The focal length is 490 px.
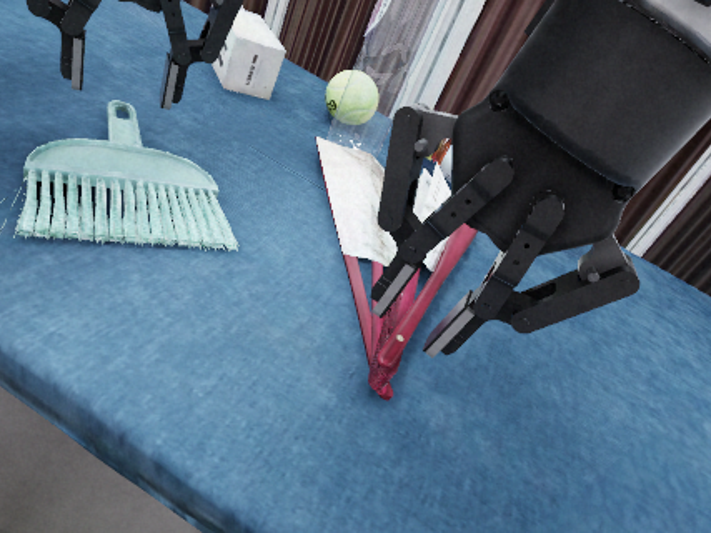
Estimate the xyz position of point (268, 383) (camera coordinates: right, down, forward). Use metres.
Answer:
(-0.046, 0.062, 0.264)

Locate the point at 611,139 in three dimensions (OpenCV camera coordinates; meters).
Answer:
(0.091, -0.045, 0.169)

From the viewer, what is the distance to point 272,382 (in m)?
0.27

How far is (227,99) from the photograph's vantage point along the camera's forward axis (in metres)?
0.55

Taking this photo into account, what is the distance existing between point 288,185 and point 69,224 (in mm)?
192

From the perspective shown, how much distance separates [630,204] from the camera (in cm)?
90.4

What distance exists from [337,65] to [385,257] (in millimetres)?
672

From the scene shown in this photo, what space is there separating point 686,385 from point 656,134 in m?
0.36

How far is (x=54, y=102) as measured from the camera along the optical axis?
1.340ft

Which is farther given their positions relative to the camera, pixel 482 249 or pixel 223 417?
pixel 482 249

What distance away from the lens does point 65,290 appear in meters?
0.27

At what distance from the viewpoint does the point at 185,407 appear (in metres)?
0.23

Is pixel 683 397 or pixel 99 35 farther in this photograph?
pixel 99 35

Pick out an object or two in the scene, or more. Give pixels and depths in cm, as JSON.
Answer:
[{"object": "light green dustpan brush", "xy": [195, 229], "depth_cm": 33.5}]

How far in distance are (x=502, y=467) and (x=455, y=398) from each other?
0.05 metres

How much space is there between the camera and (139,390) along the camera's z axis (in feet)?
0.77

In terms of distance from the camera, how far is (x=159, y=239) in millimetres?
316

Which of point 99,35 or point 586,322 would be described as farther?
point 99,35
